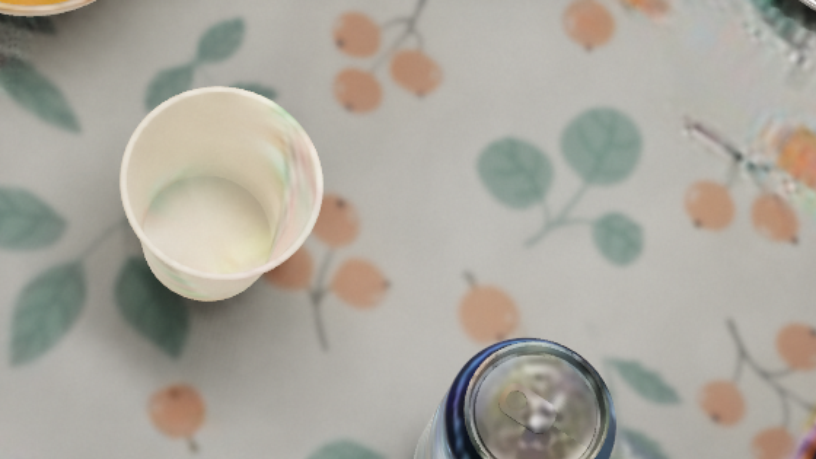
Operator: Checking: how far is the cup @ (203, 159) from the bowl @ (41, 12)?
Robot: From the cup @ (203, 159) to the bowl @ (41, 12) it is 0.3 ft.
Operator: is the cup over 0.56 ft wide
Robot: No
